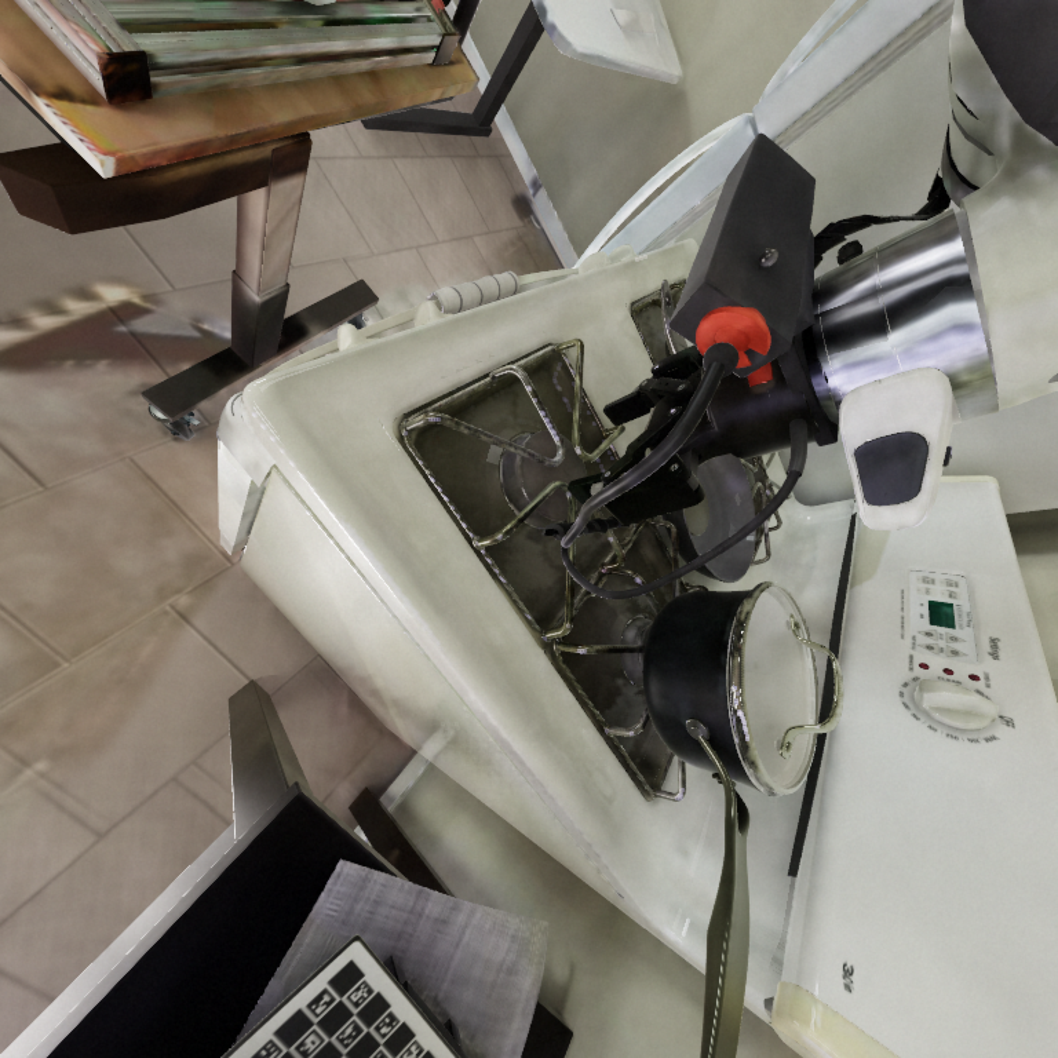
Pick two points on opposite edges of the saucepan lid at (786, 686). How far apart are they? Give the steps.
Actual size ≈ 17.0 cm
Opposite edges: (786, 586), (786, 794)
Size in pixels = 794 − 586 = 208 px
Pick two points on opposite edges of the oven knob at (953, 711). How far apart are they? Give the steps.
Actual size ≈ 4.0 cm
Opposite edges: (948, 727), (962, 686)
Size in pixels = √((962 − 948)² + (727 − 686)²) = 43 px
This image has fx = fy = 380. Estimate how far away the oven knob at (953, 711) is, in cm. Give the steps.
Depth = focal length × actual size / size in pixels = 380 × 4.0 / 43 = 35.3 cm
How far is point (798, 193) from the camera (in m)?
0.173
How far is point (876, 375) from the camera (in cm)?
15.8
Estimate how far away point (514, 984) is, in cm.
43.7
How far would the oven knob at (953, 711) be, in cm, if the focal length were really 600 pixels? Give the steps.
Depth = focal length × actual size / size in pixels = 600 × 4.0 / 43 = 55.8 cm
